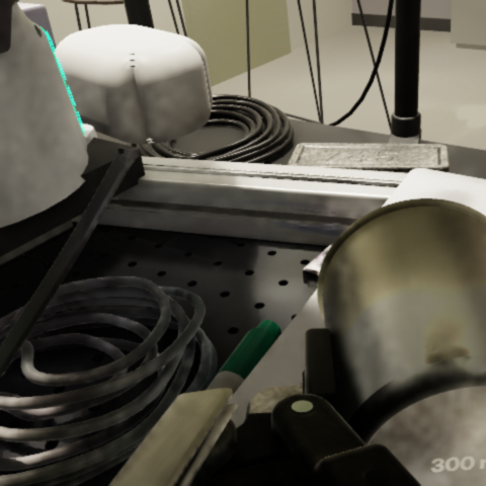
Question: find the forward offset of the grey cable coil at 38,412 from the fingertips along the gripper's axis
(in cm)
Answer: 9.2

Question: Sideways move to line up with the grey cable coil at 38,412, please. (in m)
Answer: left 0.154

